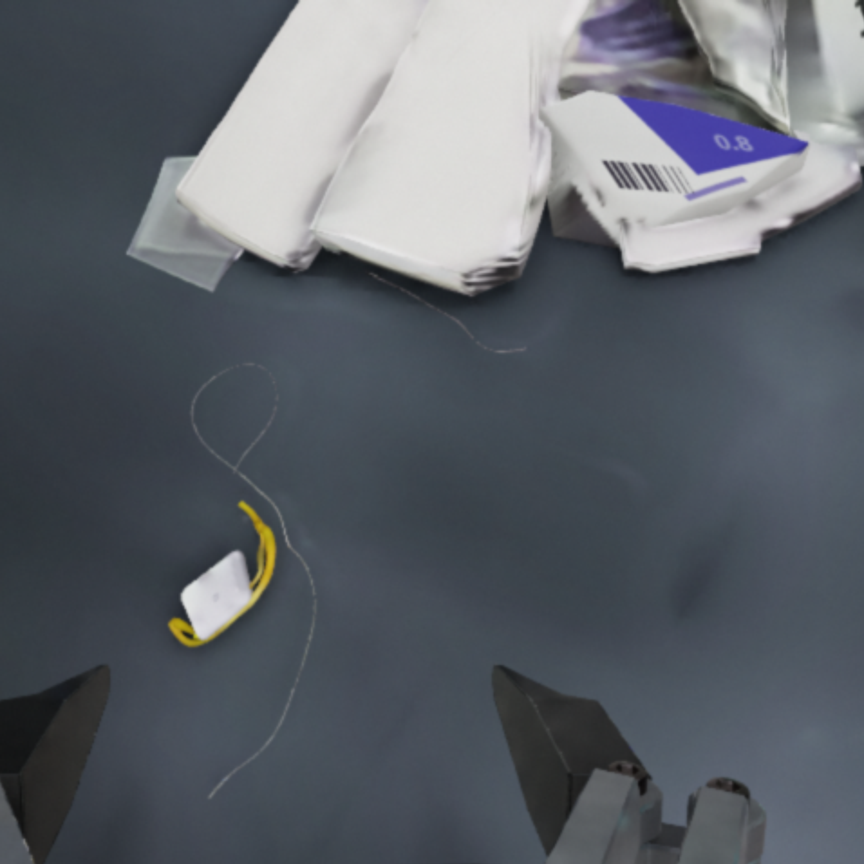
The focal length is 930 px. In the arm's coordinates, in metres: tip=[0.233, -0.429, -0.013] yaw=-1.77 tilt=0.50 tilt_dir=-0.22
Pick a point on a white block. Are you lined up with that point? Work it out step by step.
White block: pixel (205, 599)
Going straight down, the gripper lands at: (301, 696)
Error right in the image ≈ -0.029 m
Error up in the image ≈ 0.029 m
Image right, in the arm's axes = (cos(yaw), sin(yaw)) = (cos(-1.77), sin(-1.77)) = (-0.198, -0.980)
Image up, in the arm's axes = (-sin(yaw), cos(yaw)) = (0.980, -0.198)
Move = error right × image right + error up × image up = -0.029 × (-0.198, -0.980) + 0.029 × (0.980, -0.198) = (0.034, 0.023) m
Goal = tip + move = (0.233, -0.429) + (0.034, 0.023) = (0.267, -0.406) m
Length of the move = √(0.034² + 0.023²) = 0.041 m
Lined up (within 0.02 m)? 0.041 ≥ 0.02, so no
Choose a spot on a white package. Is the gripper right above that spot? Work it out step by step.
White package: pixel (640, 150)
Going straight down, the gripper lands at: (301, 696)
Error right in the image ≈ 0.117 m
Error up in the image ≈ 0.181 m
Image right, in the arm's axes = (cos(yaw), sin(yaw)) = (cos(-1.77), sin(-1.77)) = (-0.198, -0.980)
Image up, in the arm's axes = (-sin(yaw), cos(yaw)) = (0.980, -0.198)
Move = error right × image right + error up × image up = 0.117 × (-0.198, -0.980) + 0.181 × (0.980, -0.198) = (0.154, -0.150) m
Goal = tip + move = (0.233, -0.429) + (0.154, -0.150) = (0.387, -0.579) m
Length of the move = √(0.154² + (-0.150)²) = 0.215 m
Lined up (within 0.02 m)? 0.215 ≥ 0.02, so no
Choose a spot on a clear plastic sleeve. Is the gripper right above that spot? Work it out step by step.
Clear plastic sleeve: pixel (203, 266)
Going straight down, the gripper lands at: (301, 696)
Error right in the image ≈ -0.036 m
Error up in the image ≈ 0.147 m
Image right, in the arm's axes = (cos(yaw), sin(yaw)) = (cos(-1.77), sin(-1.77)) = (-0.198, -0.980)
Image up, in the arm's axes = (-sin(yaw), cos(yaw)) = (0.980, -0.198)
Move = error right × image right + error up × image up = -0.036 × (-0.198, -0.980) + 0.147 × (0.980, -0.198) = (0.151, 0.006) m
Goal = tip + move = (0.233, -0.429) + (0.151, 0.006) = (0.384, -0.423) m
Length of the move = √(0.151² + 0.006²) = 0.151 m
Lined up (within 0.02 m)? 0.151 ≥ 0.02, so no
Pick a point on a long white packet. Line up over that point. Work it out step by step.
Long white packet: pixel (414, 205)
Going straight down, the gripper lands at: (301, 696)
Error right in the image ≈ 0.038 m
Error up in the image ≈ 0.160 m
Image right, in the arm's axes = (cos(yaw), sin(yaw)) = (cos(-1.77), sin(-1.77)) = (-0.198, -0.980)
Image up, in the arm's axes = (-sin(yaw), cos(yaw)) = (0.980, -0.198)
Move = error right × image right + error up × image up = 0.038 × (-0.198, -0.980) + 0.160 × (0.980, -0.198) = (0.149, -0.069) m
Goal = tip + move = (0.233, -0.429) + (0.149, -0.069) = (0.382, -0.498) m
Length of the move = √(0.149² + (-0.069)²) = 0.164 m
Lined up before moving (within 0.02 m)? 0.164 ≥ 0.02, so no
